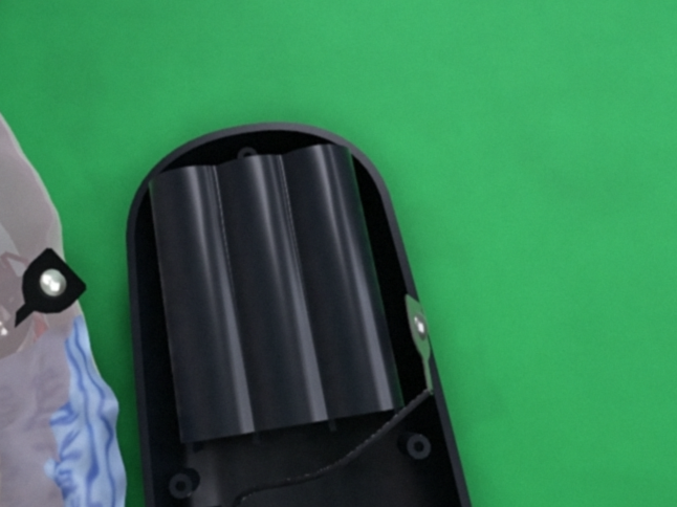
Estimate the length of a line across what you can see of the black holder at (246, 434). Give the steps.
Physical span ≈ 5.7 cm
Opposite edges: (134, 368), (432, 352)
Apparent span = √((432 − 134)² + (368 − 352)²) = 298 px
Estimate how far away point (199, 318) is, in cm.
13.8
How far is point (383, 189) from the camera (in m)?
0.151
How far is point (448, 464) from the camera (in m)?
0.137
